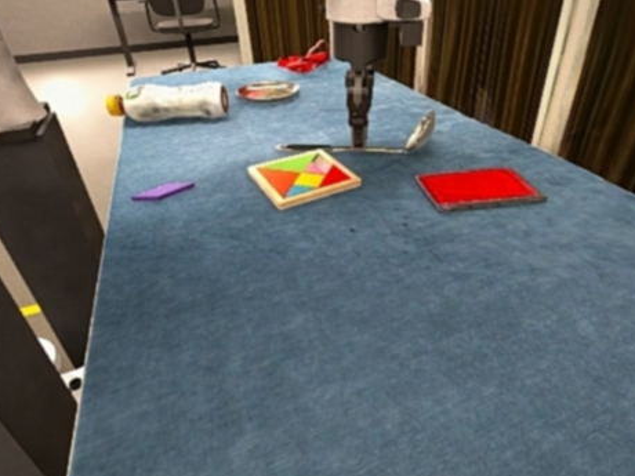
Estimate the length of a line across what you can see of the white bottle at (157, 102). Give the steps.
Actual span ≈ 19.3 cm
Opposite edges: (118, 104), (227, 100)
Span in pixels = √((227 − 118)² + (104 − 100)²) = 109 px
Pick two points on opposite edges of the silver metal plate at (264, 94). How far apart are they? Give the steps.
Actual span ≈ 13.0 cm
Opposite edges: (236, 92), (296, 92)
Span in pixels = 296 − 236 = 60 px
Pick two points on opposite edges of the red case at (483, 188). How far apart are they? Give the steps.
Actual span ≈ 13.9 cm
Opposite edges: (422, 194), (532, 184)
Span in pixels = √((532 − 422)² + (194 − 184)²) = 110 px
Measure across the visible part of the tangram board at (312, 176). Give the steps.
Actual span ≈ 11.7 cm
Opposite edges: (261, 189), (345, 168)
Span in pixels = √((345 − 261)² + (189 − 168)²) = 87 px
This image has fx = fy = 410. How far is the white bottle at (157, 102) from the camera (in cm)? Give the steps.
Depth = focal length × actual span ÷ span in pixels = 410 × 19.3 ÷ 109 = 72.6 cm
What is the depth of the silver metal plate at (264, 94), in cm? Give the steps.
Depth = focal length × actual span ÷ span in pixels = 410 × 13.0 ÷ 60 = 88.8 cm
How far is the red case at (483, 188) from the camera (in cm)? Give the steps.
Depth = focal length × actual span ÷ span in pixels = 410 × 13.9 ÷ 110 = 51.8 cm
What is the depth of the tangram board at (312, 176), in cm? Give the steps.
Depth = focal length × actual span ÷ span in pixels = 410 × 11.7 ÷ 87 = 55.1 cm
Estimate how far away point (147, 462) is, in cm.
25.3
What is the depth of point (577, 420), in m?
0.268
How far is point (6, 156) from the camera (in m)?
0.743
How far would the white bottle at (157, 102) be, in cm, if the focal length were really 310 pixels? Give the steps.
Depth = focal length × actual span ÷ span in pixels = 310 × 19.3 ÷ 109 = 54.9 cm
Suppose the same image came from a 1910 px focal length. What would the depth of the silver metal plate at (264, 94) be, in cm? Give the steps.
Depth = focal length × actual span ÷ span in pixels = 1910 × 13.0 ÷ 60 = 413.8 cm
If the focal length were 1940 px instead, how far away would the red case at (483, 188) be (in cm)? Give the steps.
Depth = focal length × actual span ÷ span in pixels = 1940 × 13.9 ÷ 110 = 245.1 cm
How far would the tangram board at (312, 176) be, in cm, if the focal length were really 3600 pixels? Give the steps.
Depth = focal length × actual span ÷ span in pixels = 3600 × 11.7 ÷ 87 = 484.1 cm
